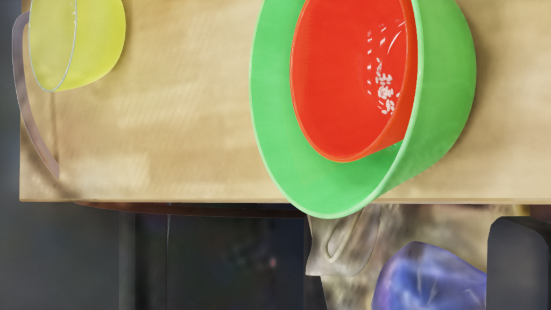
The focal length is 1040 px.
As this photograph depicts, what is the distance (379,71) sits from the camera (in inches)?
24.12

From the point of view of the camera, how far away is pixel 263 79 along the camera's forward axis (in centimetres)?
62.5

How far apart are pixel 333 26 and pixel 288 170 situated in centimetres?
8.8

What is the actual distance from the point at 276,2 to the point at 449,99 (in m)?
0.139

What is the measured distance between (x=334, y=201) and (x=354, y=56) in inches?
3.75

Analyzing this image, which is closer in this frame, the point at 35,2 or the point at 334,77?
the point at 334,77

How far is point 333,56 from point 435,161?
9.7cm

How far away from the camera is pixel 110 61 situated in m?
0.927

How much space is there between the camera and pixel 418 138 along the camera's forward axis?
0.509 m

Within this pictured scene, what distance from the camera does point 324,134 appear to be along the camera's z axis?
593mm

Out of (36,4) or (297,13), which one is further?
(36,4)

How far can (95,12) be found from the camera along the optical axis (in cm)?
89.8

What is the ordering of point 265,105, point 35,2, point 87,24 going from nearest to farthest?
1. point 265,105
2. point 87,24
3. point 35,2

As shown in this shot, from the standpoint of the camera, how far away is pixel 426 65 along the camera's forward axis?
19.50 inches

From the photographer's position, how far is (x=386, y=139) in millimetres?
539

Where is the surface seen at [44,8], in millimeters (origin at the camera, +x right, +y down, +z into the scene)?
(-218, -138, 984)

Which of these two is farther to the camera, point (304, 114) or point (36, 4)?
point (36, 4)

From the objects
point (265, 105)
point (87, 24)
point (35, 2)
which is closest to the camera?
point (265, 105)

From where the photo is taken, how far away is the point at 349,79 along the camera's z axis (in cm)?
61.4

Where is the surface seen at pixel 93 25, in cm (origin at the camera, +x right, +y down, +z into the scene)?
(-15.6, -11.1, 89.6)

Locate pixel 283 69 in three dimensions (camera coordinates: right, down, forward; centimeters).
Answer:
(0.5, -5.1, 62.6)

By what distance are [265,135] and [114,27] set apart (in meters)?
0.343
